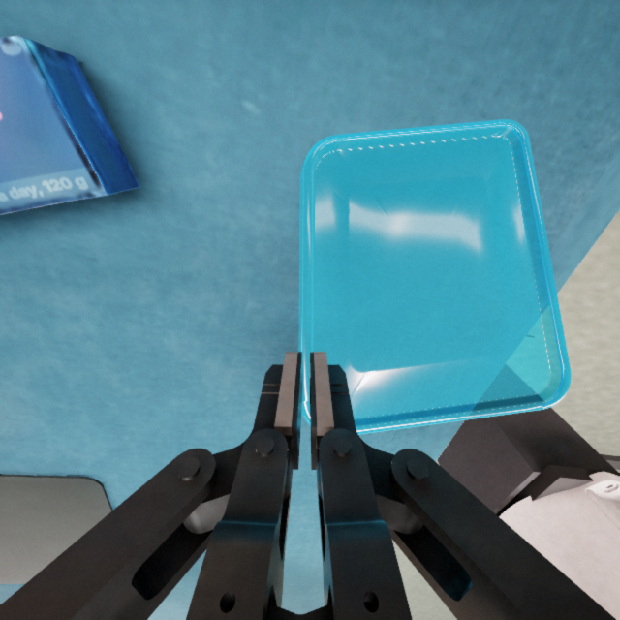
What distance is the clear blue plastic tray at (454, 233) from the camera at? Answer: Around 0.129 m
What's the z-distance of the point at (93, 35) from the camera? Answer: Around 0.121 m
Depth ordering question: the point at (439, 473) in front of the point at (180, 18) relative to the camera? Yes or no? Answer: Yes
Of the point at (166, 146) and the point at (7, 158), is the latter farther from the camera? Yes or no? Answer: No
